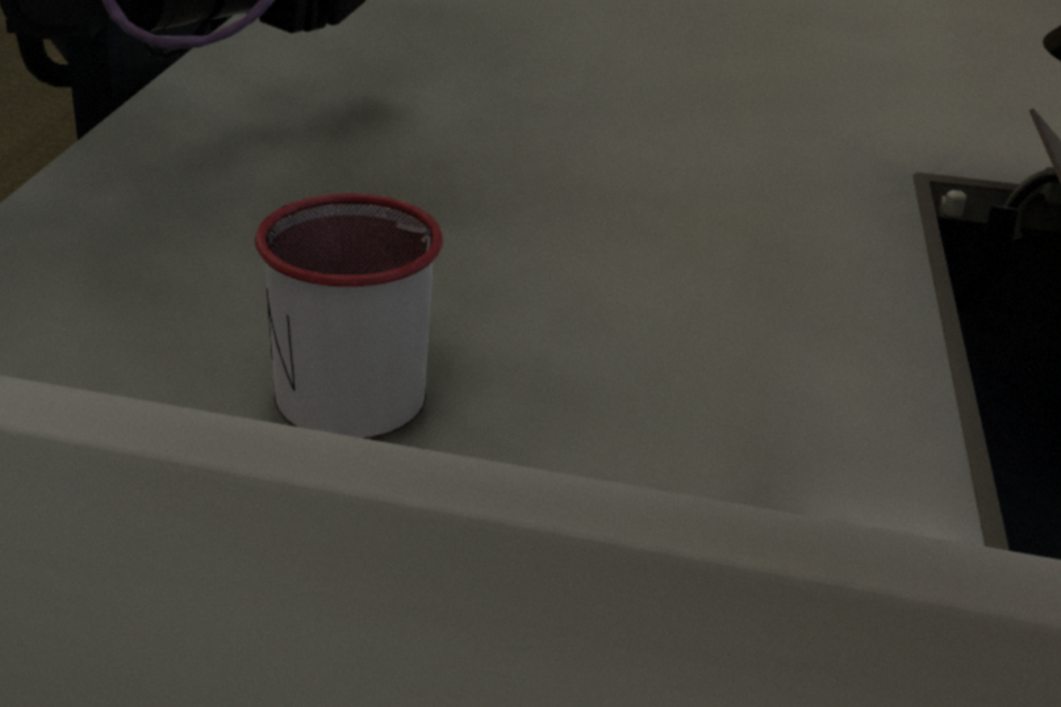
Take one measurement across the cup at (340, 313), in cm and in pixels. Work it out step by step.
Physical size ≈ 8.0 cm
Endpoints: (268, 305), (428, 323)
Size in pixels = √((428 − 268)² + (323 − 305)²) = 161 px
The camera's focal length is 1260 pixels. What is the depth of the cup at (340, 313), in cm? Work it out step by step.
Distance from the camera = focal length × physical size / size in pixels = 1260 × 8.0 / 161 = 62.6 cm
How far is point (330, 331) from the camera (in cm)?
59.8
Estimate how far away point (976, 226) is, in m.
0.928
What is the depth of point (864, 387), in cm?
68.2
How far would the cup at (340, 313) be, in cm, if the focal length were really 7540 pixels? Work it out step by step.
Distance from the camera = focal length × physical size / size in pixels = 7540 × 8.0 / 161 = 374.7 cm
